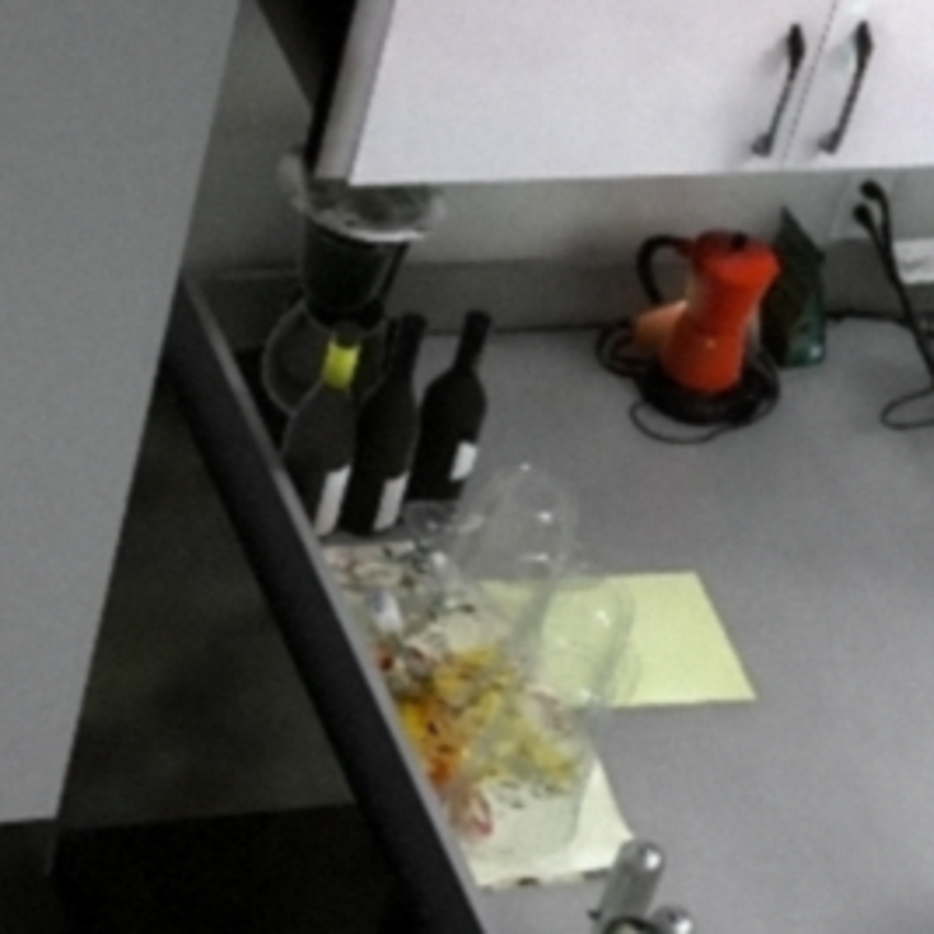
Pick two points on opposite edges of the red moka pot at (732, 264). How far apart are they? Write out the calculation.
Real size ≈ 19.7 cm
Edges: (708, 231), (708, 391)
Size in pixels = 391 − 231 = 160 px
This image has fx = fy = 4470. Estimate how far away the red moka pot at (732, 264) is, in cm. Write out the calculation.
Distance = focal length × real size / size in pixels = 4470 × 19.7 / 160 = 550.4 cm
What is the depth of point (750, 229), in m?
5.508
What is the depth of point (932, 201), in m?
5.594
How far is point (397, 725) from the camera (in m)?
4.739
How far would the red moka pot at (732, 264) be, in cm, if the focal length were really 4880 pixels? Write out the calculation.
Distance = focal length × real size / size in pixels = 4880 × 19.7 / 160 = 600.9 cm
